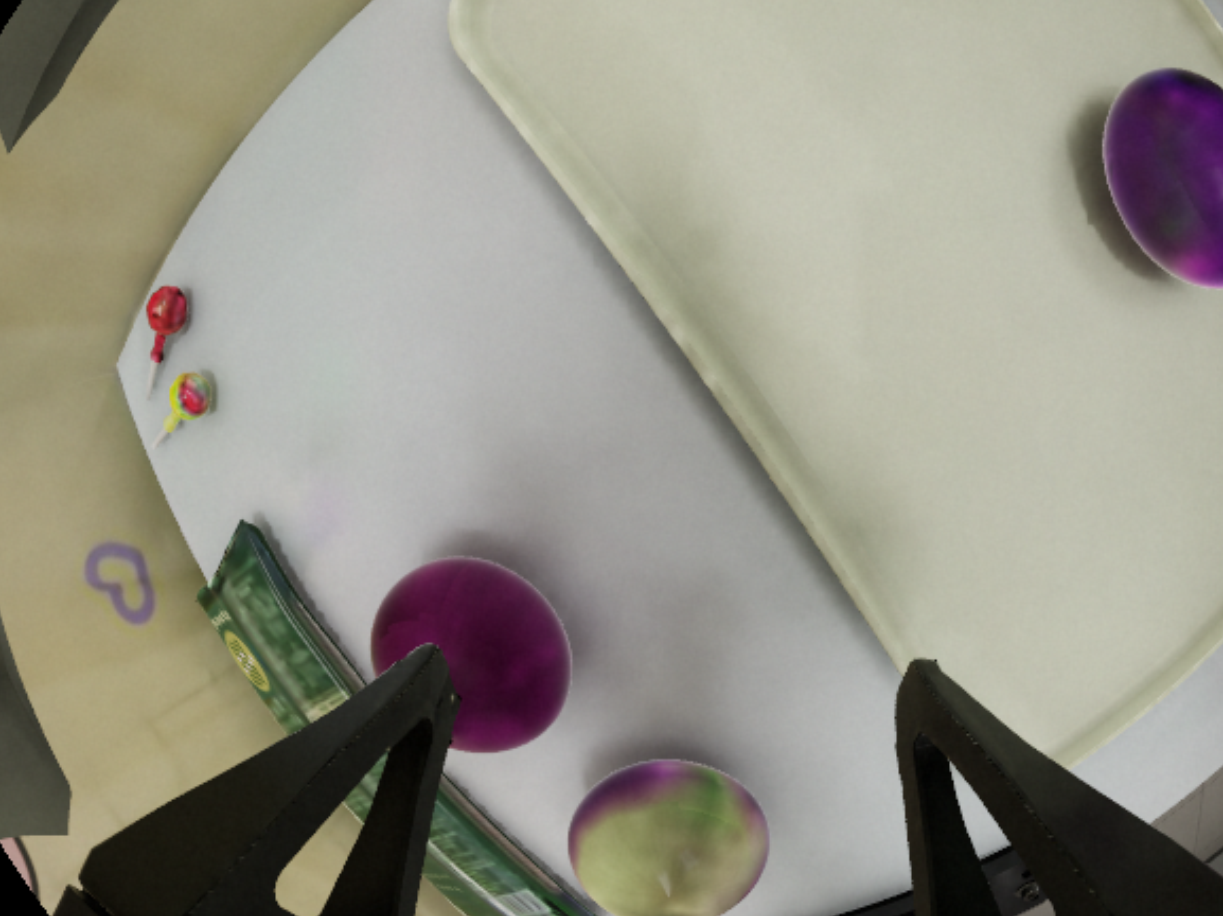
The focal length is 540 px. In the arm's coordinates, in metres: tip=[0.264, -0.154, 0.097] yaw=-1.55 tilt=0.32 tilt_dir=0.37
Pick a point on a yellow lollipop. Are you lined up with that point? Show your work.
Yellow lollipop: at (198, 395)
Spot straight below the gripper: (710, 529)
Offset right in the image: about -0.248 m
Offset up in the image: about 0.046 m
Image right, in the arm's axes = (cos(yaw), sin(yaw)) = (cos(-1.55), sin(-1.55)) = (0.021, -1.000)
Image up, in the arm's axes = (-sin(yaw), cos(yaw)) = (1.000, 0.021)
Move = offset right * image right + offset up * image up = -0.248 * (0.021, -1.000) + 0.046 * (1.000, 0.021) = (0.041, 0.249) m
Target = tip + move = (0.264, -0.154) + (0.041, 0.249) = (0.305, 0.095) m
Length of the move = sqrt(0.041^2 + 0.249^2) = 0.252 m
Lined up (within 0.02 m)? 0.252 >= 0.02, so no
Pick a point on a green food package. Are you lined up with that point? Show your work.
Green food package: at (289, 649)
Spot straight below the gripper: (710, 529)
Offset right in the image: about -0.199 m
Offset up in the image: about -0.078 m
Image right, in the arm's axes = (cos(yaw), sin(yaw)) = (cos(-1.55), sin(-1.55)) = (0.021, -1.000)
Image up, in the arm's axes = (-sin(yaw), cos(yaw)) = (1.000, 0.021)
Move = offset right * image right + offset up * image up = -0.199 * (0.021, -1.000) + (-0.078) * (1.000, 0.021) = (-0.082, 0.197) m
Target = tip + move = (0.264, -0.154) + (-0.082, 0.197) = (0.182, 0.043) m
Length of the move = sqrt((-0.082)^2 + 0.197^2) = 0.213 m
Lined up (within 0.02 m)? 0.213 >= 0.02, so no
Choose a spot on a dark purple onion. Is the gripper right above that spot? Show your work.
Dark purple onion: at (1158, 149)
Spot straight below the gripper: (710, 529)
Offset right in the image: about 0.136 m
Offset up in the image: about 0.130 m
Image right, in the arm's axes = (cos(yaw), sin(yaw)) = (cos(-1.55), sin(-1.55)) = (0.021, -1.000)
Image up, in the arm's axes = (-sin(yaw), cos(yaw)) = (1.000, 0.021)
Move = offset right * image right + offset up * image up = 0.136 * (0.021, -1.000) + 0.130 * (1.000, 0.021) = (0.133, -0.133) m
Target = tip + move = (0.264, -0.154) + (0.133, -0.133) = (0.397, -0.287) m
Length of the move = sqrt(0.133^2 + (-0.133)^2) = 0.188 m
Lined up (within 0.02 m)? 0.188 >= 0.02, so no
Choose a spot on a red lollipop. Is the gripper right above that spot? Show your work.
Red lollipop: at (166, 316)
Spot straight below the gripper: (710, 529)
Offset right in the image: about -0.275 m
Offset up in the image: about 0.088 m
Image right, in the arm's axes = (cos(yaw), sin(yaw)) = (cos(-1.55), sin(-1.55)) = (0.021, -1.000)
Image up, in the arm's axes = (-sin(yaw), cos(yaw)) = (1.000, 0.021)
Move = offset right * image right + offset up * image up = -0.275 * (0.021, -1.000) + 0.088 * (1.000, 0.021) = (0.082, 0.277) m
Target = tip + move = (0.264, -0.154) + (0.082, 0.277) = (0.346, 0.123) m
Length of the move = sqrt(0.082^2 + 0.277^2) = 0.289 m
Lined up (within 0.02 m)? 0.289 >= 0.02, so no
